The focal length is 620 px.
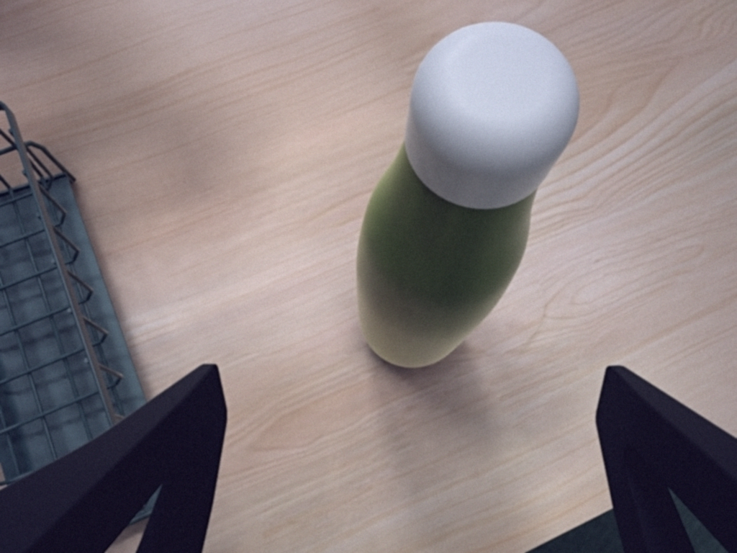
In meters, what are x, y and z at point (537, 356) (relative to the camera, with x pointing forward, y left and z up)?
(0.407, -0.111, -0.053)

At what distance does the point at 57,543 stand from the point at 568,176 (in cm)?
43.0

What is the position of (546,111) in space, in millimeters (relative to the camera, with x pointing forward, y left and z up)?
(147, -42, 39)

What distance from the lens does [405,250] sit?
0.212 metres

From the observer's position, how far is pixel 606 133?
1.495 ft

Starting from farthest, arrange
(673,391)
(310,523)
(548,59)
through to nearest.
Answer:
(673,391) > (310,523) > (548,59)

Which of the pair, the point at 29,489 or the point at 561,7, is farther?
the point at 561,7

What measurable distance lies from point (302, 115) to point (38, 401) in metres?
0.255

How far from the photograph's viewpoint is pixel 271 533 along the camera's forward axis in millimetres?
372

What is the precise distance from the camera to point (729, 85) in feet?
1.545

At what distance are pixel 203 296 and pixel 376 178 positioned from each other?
145 mm

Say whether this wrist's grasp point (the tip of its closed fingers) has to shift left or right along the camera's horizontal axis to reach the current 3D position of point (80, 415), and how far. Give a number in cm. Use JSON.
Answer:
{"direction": "left", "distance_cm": 17.2}

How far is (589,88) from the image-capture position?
1.529 feet

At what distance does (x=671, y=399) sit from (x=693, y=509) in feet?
0.062

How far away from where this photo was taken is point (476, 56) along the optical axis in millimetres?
150

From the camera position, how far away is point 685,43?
48.0 centimetres

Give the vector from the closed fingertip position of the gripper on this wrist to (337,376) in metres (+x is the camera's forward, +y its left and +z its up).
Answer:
(0.280, 0.027, -0.043)

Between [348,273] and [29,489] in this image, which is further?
[348,273]

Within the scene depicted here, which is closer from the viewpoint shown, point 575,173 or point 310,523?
point 310,523

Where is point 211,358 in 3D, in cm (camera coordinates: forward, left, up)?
(40.0, 10.2, -5.3)

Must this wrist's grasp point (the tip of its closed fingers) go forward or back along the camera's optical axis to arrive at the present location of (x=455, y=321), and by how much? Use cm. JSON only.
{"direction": "forward", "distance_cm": 13.5}

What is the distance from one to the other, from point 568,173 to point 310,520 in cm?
29.4

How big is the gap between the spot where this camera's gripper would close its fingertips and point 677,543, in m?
0.051

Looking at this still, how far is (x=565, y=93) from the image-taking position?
149mm

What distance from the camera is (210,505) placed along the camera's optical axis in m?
0.112

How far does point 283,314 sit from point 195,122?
0.157 meters

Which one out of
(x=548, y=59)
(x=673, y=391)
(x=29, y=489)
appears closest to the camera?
(x=29, y=489)
